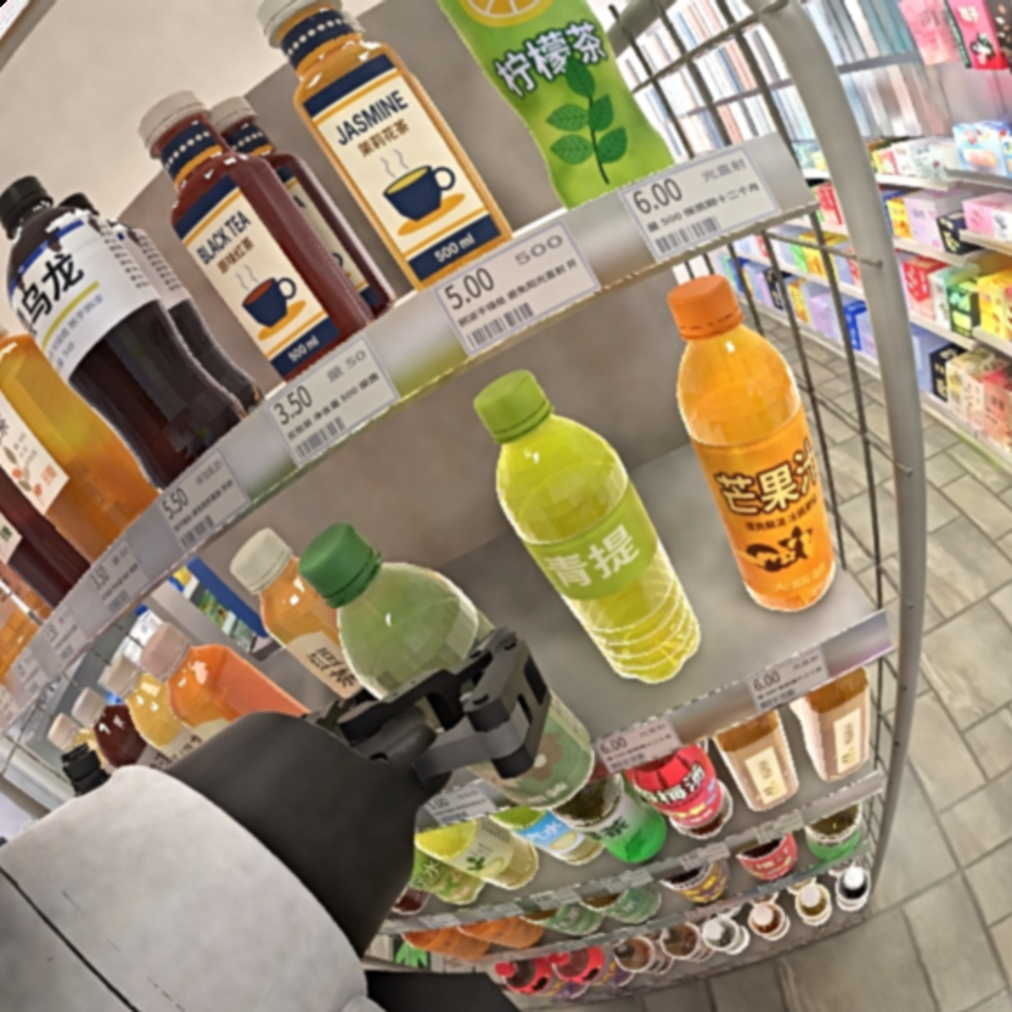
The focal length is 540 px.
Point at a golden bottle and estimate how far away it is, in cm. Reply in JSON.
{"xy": [402, 156], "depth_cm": 19.3}
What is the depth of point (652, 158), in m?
0.202
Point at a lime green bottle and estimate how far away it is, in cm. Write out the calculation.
Pixel: (638, 637)
Opposite edges: (552, 582), (651, 521)
Apparent size = sqrt((651 - 552)^2 + (582 - 521)^2) = 116 px
Real size: about 6.1 cm
Distance from the camera = focal length * real size / apparent size = 540 * 6.1 / 116 = 28.4 cm
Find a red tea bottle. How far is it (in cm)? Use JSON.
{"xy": [294, 313], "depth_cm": 24.3}
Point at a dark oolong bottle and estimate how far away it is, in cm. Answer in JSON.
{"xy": [102, 310], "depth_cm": 17.0}
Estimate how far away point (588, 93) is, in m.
0.180
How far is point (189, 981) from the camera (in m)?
0.054
